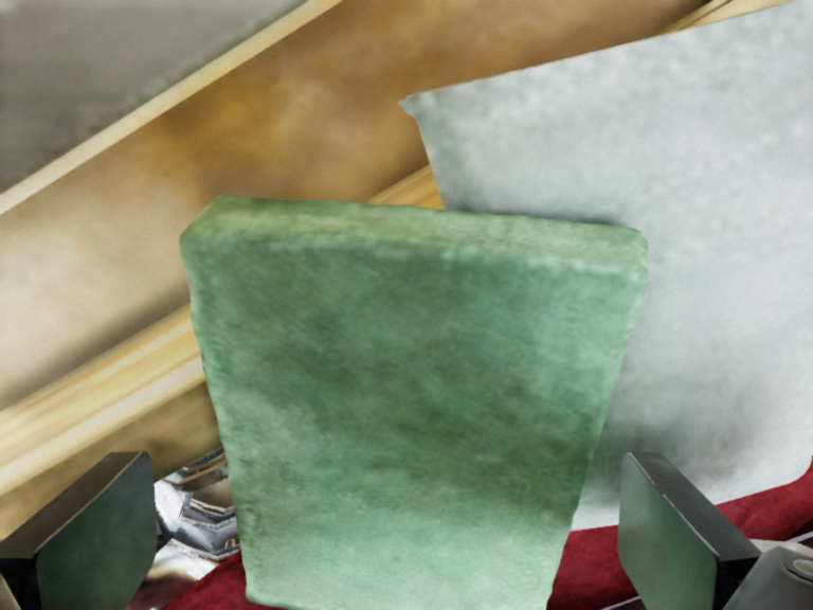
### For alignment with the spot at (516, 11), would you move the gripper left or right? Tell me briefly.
right

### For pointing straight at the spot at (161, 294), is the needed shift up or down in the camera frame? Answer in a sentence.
Move up in the image.

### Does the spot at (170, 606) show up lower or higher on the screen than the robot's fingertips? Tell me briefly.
In the picture, the spot at (170, 606) appears lower than the robot's fingertips.

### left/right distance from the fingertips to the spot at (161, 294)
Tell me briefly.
0.066 metres left, roughly.

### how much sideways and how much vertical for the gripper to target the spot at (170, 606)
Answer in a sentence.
Shift 0.054 metres left and 0.045 metres down.

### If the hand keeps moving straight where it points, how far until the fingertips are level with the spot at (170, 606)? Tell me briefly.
0.021 metres forward.

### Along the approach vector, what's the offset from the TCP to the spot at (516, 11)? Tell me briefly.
About 0.052 metres.

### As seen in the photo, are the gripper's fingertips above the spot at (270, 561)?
Yes.

